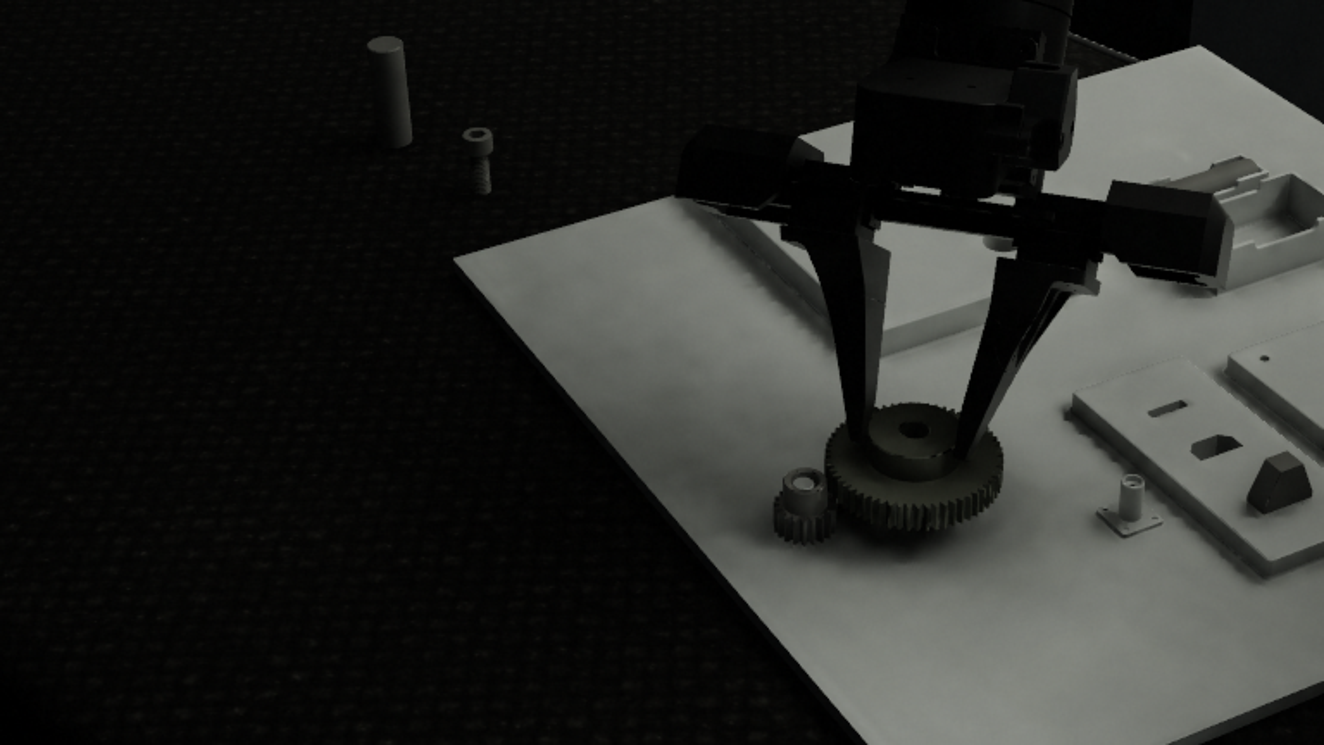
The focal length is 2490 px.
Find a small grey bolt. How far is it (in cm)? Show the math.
Pixel: (476, 150)
Opposite edges: (477, 127), (477, 194)
Span in the image = 194 - 127 = 67 px
Physical span ≈ 3.0 cm
Distance = focal length · physical span / span in the image = 2490 · 3.0 / 67 = 111.5 cm
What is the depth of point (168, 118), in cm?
116.7
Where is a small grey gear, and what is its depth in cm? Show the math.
Pixel: (795, 507)
Opposite edges: (805, 467), (805, 544)
Span in the image = 544 - 467 = 77 px
Physical span ≈ 2.7 cm
Distance = focal length · physical span / span in the image = 2490 · 2.7 / 77 = 87.3 cm
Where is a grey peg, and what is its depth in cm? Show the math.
Pixel: (383, 76)
Opposite edges: (383, 36), (396, 148)
Span in the image = √((396 - 383)² + (148 - 36)²) = 113 px
Physical span ≈ 5.1 cm
Distance = focal length · physical span / span in the image = 2490 · 5.1 / 113 = 112.4 cm
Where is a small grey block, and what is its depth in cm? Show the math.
Pixel: (1283, 471)
Opposite edges: (1248, 492), (1306, 471)
Span in the image = √((1306 - 1248)² + (492 - 471)²) = 62 px
Physical span ≈ 2.1 cm
Distance = focal length · physical span / span in the image = 2490 · 2.1 / 62 = 84.3 cm
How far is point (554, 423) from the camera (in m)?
0.952
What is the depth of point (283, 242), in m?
1.070
